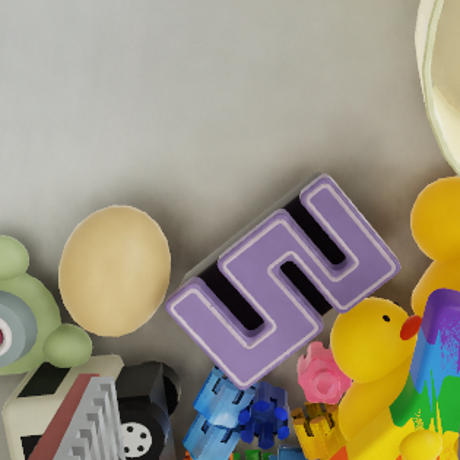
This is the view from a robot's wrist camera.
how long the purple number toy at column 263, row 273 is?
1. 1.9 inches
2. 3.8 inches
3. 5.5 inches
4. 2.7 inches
4
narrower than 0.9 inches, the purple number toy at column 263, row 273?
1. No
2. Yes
1
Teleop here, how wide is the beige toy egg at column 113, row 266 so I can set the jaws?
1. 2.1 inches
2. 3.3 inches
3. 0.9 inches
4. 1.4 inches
4
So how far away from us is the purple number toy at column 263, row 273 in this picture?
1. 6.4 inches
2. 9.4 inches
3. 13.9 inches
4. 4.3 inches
2
